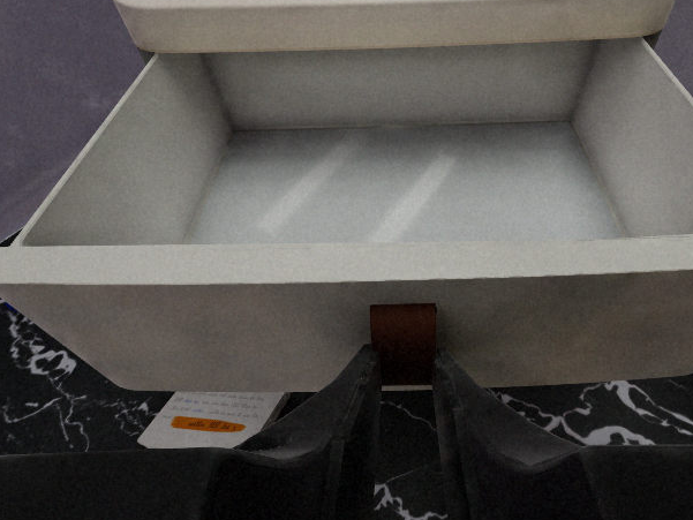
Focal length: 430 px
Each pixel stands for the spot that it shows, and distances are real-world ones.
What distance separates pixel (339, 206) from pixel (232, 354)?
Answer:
4.3 in
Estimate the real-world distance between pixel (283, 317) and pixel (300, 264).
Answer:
0.8 in
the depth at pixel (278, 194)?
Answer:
9.9 in
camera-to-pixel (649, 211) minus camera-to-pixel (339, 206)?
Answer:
-2.3 in
